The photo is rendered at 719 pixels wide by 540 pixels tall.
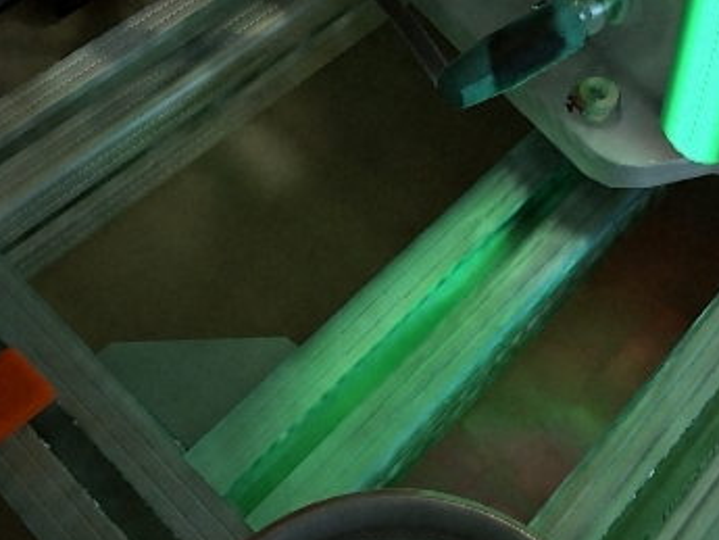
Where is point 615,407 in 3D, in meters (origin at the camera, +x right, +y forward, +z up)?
(0.077, 0.274, -0.041)

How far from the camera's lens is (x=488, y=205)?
0.265 m

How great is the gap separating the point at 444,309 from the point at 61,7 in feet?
0.650

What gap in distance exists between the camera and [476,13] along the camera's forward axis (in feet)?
0.874

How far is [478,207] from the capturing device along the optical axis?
0.868 ft

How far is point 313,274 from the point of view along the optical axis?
298 millimetres

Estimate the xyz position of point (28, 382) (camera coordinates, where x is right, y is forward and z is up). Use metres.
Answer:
(-0.082, 0.235, -0.028)

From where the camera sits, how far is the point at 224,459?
231 millimetres

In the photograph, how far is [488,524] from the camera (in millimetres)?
104

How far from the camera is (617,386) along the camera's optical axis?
277mm

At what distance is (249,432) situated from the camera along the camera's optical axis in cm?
23.4

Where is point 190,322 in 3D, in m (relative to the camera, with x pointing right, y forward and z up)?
(-0.052, 0.291, -0.016)

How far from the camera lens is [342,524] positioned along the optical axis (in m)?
0.107

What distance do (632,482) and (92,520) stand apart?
0.130 meters

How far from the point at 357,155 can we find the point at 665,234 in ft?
0.355

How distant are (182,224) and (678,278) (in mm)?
164
